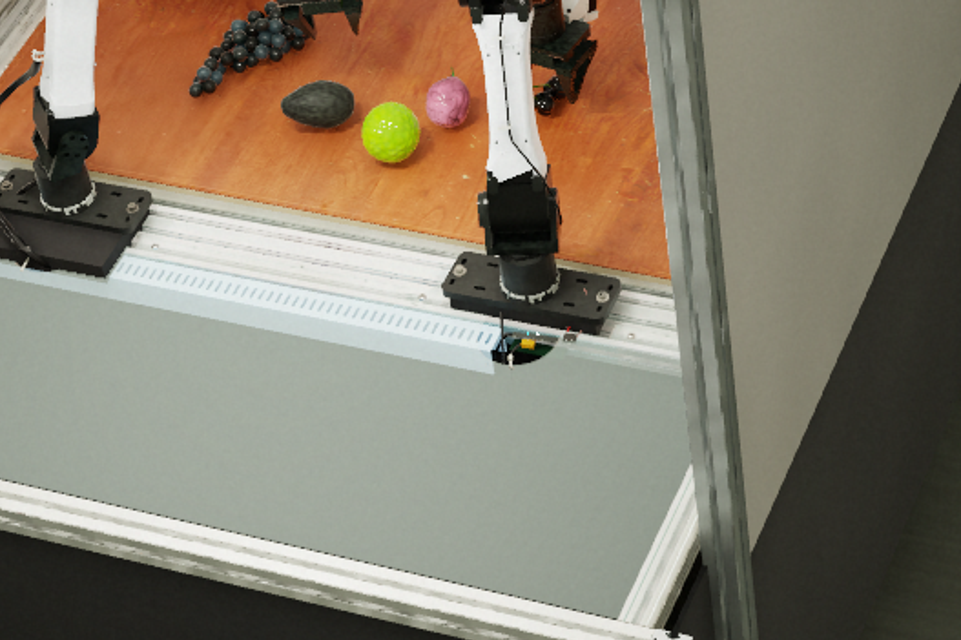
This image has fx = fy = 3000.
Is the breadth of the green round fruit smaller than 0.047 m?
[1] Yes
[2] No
2
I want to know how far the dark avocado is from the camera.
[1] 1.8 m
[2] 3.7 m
2
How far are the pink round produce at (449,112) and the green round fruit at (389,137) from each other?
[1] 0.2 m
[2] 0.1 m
2
